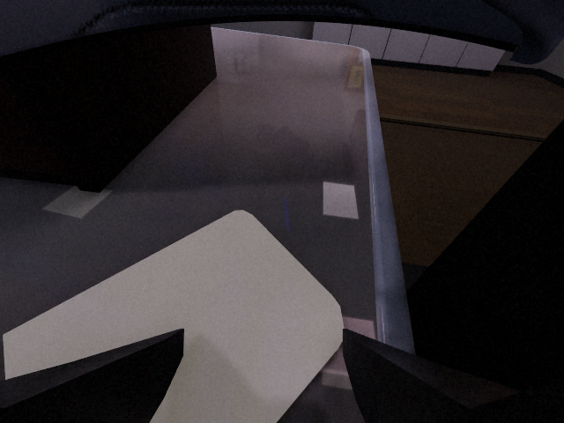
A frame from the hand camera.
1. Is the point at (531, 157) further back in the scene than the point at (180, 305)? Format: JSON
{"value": true}
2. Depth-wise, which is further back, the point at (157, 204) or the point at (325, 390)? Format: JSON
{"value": "point at (157, 204)"}
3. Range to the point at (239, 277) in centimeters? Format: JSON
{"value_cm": 11.6}
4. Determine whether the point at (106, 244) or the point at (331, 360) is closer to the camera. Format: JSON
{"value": "point at (331, 360)"}
